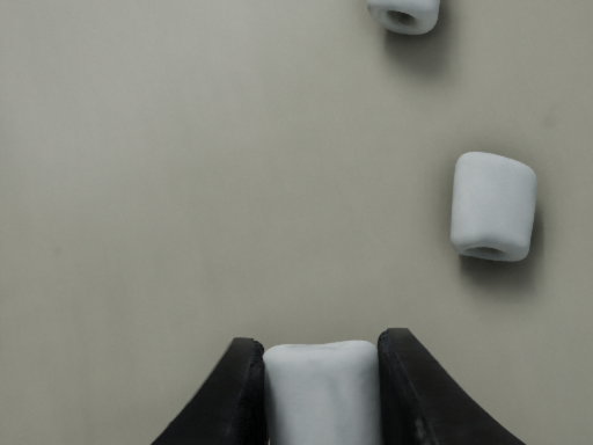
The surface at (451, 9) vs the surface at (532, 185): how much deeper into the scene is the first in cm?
Approx. 2.6 centimetres.
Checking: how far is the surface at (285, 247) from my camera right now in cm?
Approx. 17.4 centimetres.
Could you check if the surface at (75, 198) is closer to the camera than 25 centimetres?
Yes.
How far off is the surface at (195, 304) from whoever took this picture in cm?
Approx. 17.1 centimetres.
